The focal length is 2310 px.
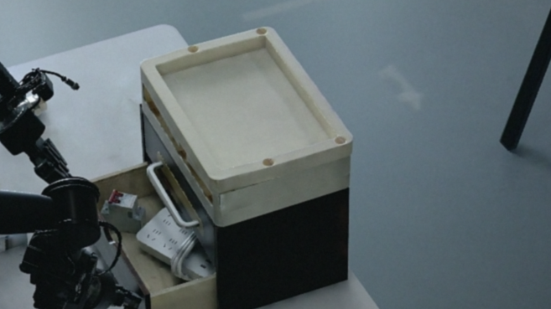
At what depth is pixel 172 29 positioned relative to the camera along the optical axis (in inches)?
178.74

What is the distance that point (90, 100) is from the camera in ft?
14.352

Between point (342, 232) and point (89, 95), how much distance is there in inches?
27.80

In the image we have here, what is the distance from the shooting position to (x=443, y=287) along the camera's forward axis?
198.89 inches

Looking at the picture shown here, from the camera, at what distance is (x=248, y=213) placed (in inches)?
149.20

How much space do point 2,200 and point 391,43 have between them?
246.7cm

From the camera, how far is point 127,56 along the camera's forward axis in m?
4.476

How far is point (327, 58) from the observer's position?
18.618ft

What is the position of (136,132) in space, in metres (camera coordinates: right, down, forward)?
(-0.259, -0.041, 4.300)

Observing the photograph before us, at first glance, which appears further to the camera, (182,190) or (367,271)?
(367,271)

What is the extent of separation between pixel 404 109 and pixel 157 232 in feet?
5.283

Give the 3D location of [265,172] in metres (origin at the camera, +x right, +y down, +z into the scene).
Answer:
(-0.016, 0.030, 3.748)

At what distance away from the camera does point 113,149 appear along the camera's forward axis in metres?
4.264

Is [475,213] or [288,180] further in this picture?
[475,213]

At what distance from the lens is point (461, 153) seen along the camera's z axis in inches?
212.42

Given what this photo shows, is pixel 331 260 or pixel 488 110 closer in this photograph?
pixel 331 260

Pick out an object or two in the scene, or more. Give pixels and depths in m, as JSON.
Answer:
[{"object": "cream box", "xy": [272, 146], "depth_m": 3.821}]

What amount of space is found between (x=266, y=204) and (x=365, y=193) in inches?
59.51
